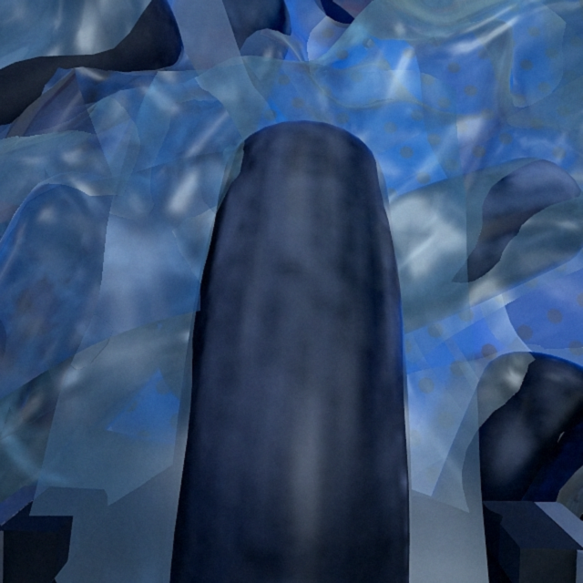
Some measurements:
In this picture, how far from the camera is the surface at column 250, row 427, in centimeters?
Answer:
6.8 centimeters
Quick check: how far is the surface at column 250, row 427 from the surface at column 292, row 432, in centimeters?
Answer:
0.7 centimeters
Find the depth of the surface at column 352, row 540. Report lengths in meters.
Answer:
0.063 meters
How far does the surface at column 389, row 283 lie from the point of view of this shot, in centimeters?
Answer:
8.5 centimeters
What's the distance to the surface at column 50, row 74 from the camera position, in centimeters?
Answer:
10.0 centimeters
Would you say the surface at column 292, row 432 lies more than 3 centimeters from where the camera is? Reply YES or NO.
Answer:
YES
